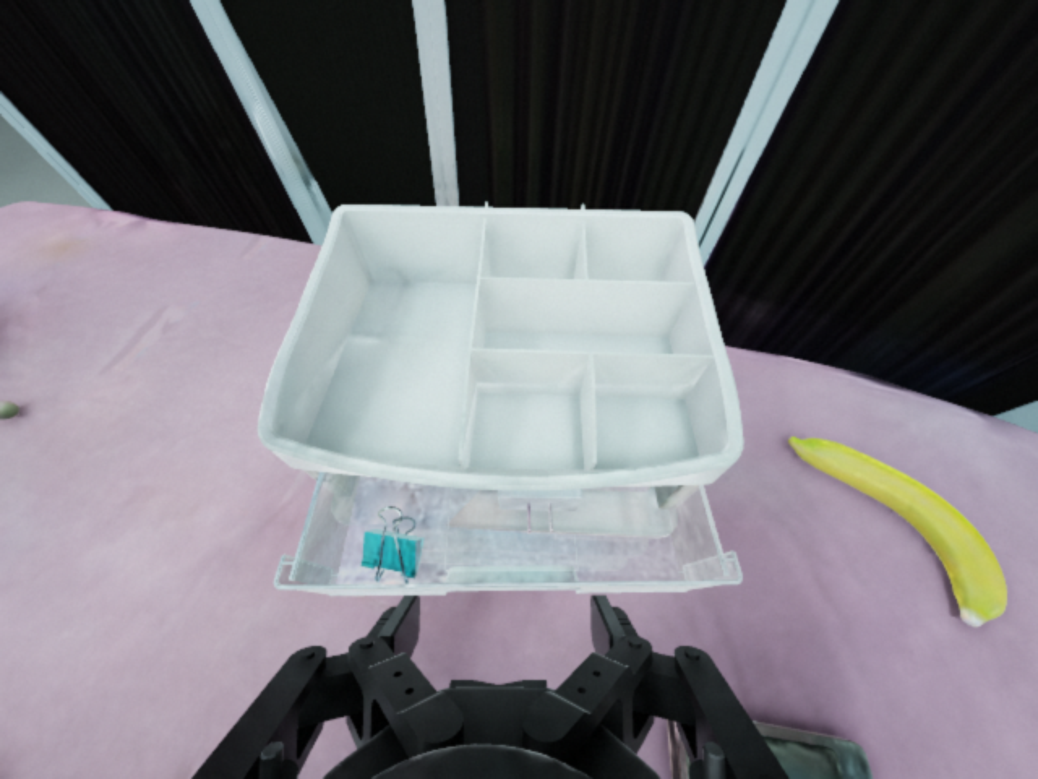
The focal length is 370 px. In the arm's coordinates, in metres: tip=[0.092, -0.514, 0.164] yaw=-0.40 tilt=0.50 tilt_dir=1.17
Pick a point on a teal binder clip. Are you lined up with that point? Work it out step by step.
Teal binder clip: at (386, 554)
Going straight down, the gripper lands at: (510, 620)
Gap right in the image: about -0.067 m
Gap up in the image: about 0.027 m
Image right, in the arm's axes = (cos(yaw), sin(yaw)) = (cos(-0.40), sin(-0.40)) = (0.921, -0.389)
Image up, in the arm's axes = (-sin(yaw), cos(yaw)) = (0.389, 0.921)
Move = gap right * image right + gap up * image up = -0.067 * (0.921, -0.389) + 0.027 * (0.389, 0.921) = (-0.051, 0.051) m
Goal = tip + move = (0.092, -0.514) + (-0.051, 0.051) = (0.041, -0.463) m
Length of the move = sqrt((-0.051)^2 + 0.051^2) = 0.072 m
Lined up (within 0.02 m)? 0.072 >= 0.02, so no
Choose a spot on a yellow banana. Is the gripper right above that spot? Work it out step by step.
Yellow banana: at (913, 500)
Going straight down, the gripper lands at: (510, 620)
Gap right in the image: about 0.367 m
Gap up in the image: about 0.093 m
Image right, in the arm's axes = (cos(yaw), sin(yaw)) = (cos(-0.40), sin(-0.40)) = (0.921, -0.389)
Image up, in the arm's axes = (-sin(yaw), cos(yaw)) = (0.389, 0.921)
Move = gap right * image right + gap up * image up = 0.367 * (0.921, -0.389) + 0.093 * (0.389, 0.921) = (0.374, -0.057) m
Goal = tip + move = (0.092, -0.514) + (0.374, -0.057) = (0.466, -0.571) m
Length of the move = sqrt(0.374^2 + (-0.057)^2) = 0.378 m
Lined up (within 0.02 m)? 0.378 >= 0.02, so no
